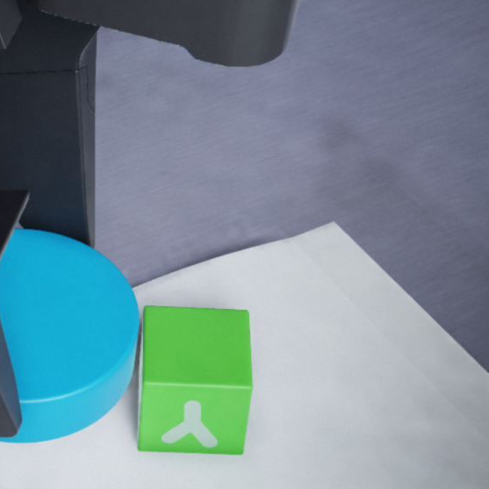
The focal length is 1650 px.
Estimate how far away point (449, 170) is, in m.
0.502
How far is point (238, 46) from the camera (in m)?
0.268
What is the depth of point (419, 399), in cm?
43.2
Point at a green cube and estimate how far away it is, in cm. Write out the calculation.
Location: (180, 380)
Edges: (193, 452), (198, 308)
Apparent size = √((198 - 193)² + (452 - 308)²) = 144 px
Actual size ≈ 3.6 cm
Depth = focal length × actual size / apparent size = 1650 × 3.6 / 144 = 41.2 cm
